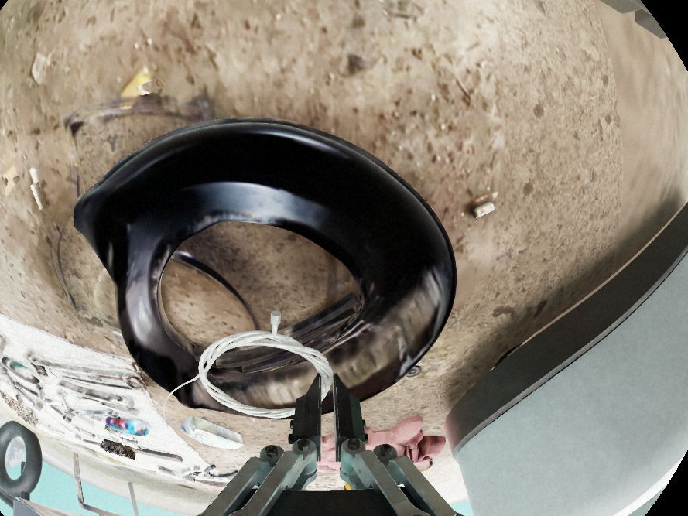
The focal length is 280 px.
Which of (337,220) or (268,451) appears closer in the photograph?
(268,451)

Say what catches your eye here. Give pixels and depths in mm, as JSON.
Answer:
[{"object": "glossy black curved shell", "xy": [379, 210], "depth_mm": 180}, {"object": "silver coiled cable", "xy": [297, 348], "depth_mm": 140}]

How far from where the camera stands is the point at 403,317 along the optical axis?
22.8 centimetres

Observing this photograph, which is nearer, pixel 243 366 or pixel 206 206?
pixel 206 206

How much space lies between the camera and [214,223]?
0.550 ft

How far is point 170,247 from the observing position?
0.579 ft

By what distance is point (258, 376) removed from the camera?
26.2 centimetres

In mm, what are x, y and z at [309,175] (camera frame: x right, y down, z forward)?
(-21, -50, 165)

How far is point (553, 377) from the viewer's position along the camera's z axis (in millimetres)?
187

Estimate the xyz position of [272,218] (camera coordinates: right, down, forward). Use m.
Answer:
(-0.046, -0.025, 0.176)

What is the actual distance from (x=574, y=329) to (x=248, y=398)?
32.4 centimetres

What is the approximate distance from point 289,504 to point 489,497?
241 mm

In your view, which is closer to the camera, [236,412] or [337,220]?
[337,220]

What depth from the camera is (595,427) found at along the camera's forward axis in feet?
0.431

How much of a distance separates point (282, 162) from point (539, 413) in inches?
11.03

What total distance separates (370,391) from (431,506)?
6.89 inches

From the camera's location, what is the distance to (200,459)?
0.442 metres

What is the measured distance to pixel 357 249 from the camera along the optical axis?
0.201 meters
